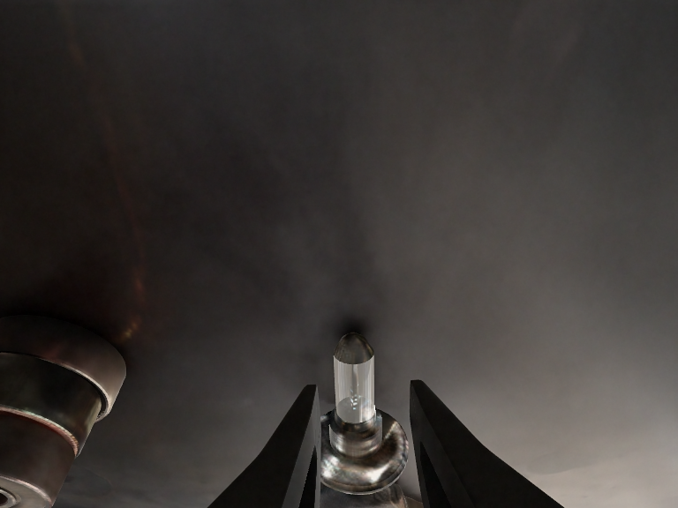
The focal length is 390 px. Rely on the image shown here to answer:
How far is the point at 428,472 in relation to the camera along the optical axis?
9.2 centimetres

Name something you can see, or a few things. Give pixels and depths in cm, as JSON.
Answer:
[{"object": "large dark bearing", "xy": [51, 339], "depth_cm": 10.3}, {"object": "headlight bulb", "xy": [357, 444], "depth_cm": 11.5}, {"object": "large sealed bearing", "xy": [76, 404], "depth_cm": 10.1}]

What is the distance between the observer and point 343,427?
117 mm

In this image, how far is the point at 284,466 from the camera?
68 mm

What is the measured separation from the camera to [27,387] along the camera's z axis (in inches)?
3.69

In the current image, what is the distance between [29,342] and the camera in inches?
3.96

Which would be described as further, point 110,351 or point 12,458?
point 110,351

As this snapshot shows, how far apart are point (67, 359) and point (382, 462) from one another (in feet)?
0.302

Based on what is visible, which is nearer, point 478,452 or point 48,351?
point 478,452

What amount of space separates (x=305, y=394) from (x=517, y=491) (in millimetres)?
52

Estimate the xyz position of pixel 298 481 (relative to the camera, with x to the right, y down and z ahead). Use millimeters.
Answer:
(-7, 42, 72)

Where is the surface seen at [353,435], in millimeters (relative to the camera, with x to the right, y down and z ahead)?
(4, 53, 115)

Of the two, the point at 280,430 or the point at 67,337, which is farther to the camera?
the point at 67,337

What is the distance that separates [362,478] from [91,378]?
8.0cm

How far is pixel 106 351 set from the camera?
0.371ft

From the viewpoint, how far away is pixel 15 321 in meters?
0.105

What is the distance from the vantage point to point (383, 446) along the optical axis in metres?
0.122
